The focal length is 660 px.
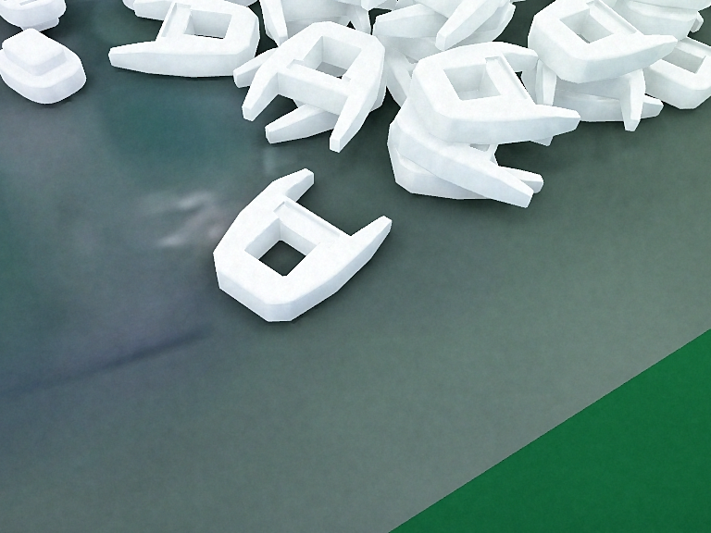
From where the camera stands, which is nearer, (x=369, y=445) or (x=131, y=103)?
(x=369, y=445)

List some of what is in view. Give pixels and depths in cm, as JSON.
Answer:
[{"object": "white cap", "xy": [39, 81], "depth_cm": 13.8}]

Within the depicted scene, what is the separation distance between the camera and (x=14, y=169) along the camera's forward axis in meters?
0.132

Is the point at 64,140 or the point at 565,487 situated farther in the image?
the point at 64,140

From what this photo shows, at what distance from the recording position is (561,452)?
0.342 ft

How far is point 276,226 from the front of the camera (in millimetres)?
120

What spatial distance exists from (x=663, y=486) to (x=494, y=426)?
0.028 meters

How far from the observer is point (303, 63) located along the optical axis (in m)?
0.135

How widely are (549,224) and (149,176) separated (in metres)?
0.081

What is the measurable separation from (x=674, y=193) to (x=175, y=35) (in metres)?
0.116

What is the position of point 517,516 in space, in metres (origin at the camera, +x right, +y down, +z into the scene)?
(0.025, 0.038, 0.098)

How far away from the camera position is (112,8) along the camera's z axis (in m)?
0.163

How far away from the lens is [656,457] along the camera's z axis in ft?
0.343

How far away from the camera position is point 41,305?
11.5 cm

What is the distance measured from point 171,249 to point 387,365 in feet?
0.149

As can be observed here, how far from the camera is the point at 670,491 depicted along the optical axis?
0.332ft

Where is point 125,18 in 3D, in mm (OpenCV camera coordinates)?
(-55, -59, 161)

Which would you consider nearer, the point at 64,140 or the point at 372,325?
the point at 372,325
